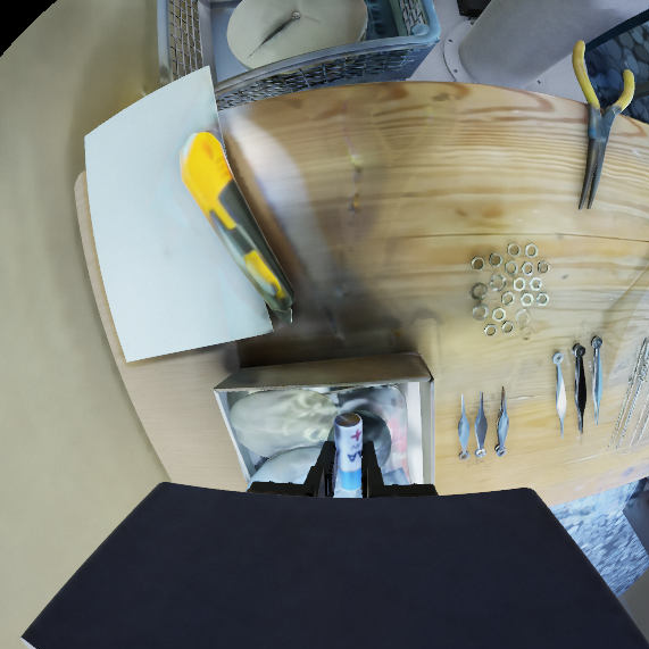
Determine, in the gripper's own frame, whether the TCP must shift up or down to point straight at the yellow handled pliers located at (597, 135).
Up.

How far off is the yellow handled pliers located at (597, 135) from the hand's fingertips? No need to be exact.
29cm.

